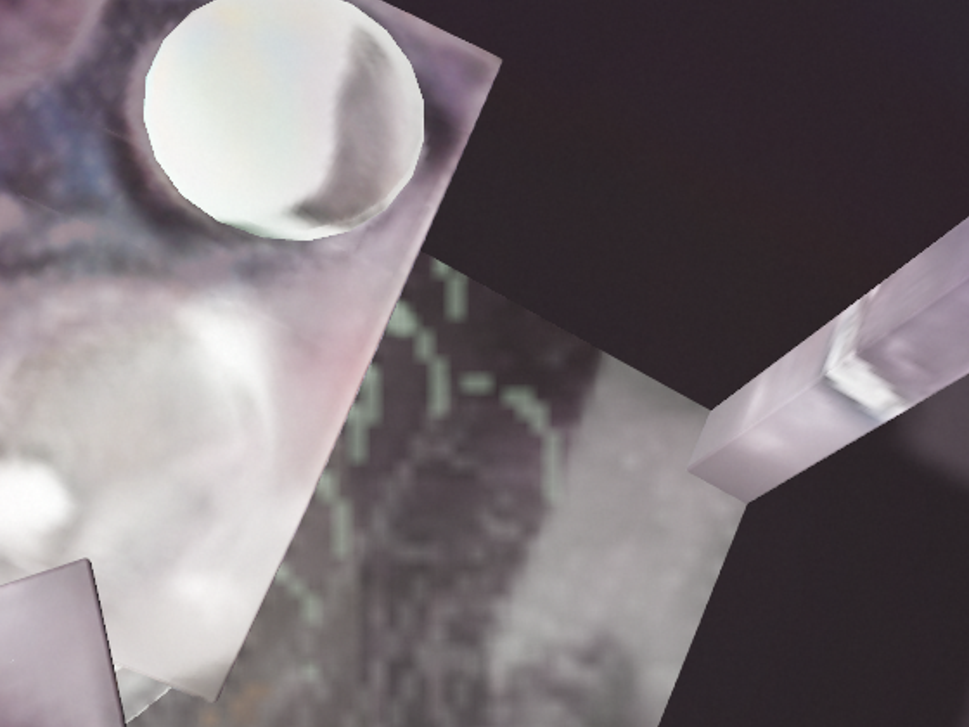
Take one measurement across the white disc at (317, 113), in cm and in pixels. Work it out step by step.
True size ≈ 10.6 cm
Endpoints: (143, 113), (423, 113)
Size in pixels = 423 - 143 = 280 px
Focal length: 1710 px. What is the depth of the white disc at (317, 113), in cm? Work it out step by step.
Distance = focal length · true size / size in pixels = 1710 · 10.6 / 280 = 64.7 cm
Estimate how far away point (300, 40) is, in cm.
65.5
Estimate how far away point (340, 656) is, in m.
0.77
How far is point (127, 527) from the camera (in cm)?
59.0
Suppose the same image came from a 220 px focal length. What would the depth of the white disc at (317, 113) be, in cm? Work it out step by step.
Distance = focal length · true size / size in pixels = 220 · 10.6 / 280 = 8.3 cm
